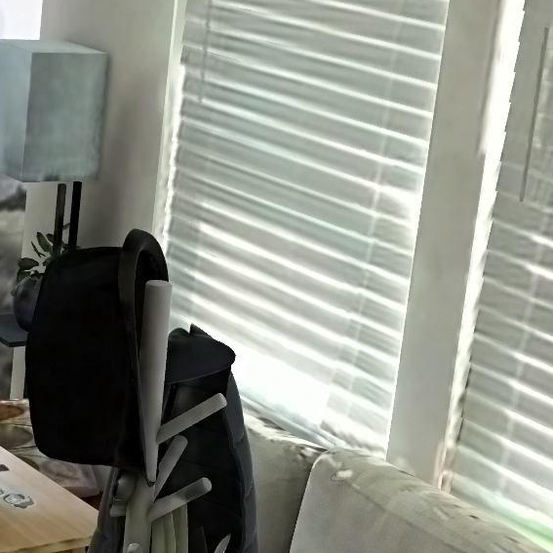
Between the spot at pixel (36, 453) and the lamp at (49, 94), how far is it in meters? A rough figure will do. About 0.9 metres.
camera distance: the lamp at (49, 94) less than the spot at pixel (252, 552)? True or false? False.
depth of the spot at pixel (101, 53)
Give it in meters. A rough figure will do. About 4.4 metres.
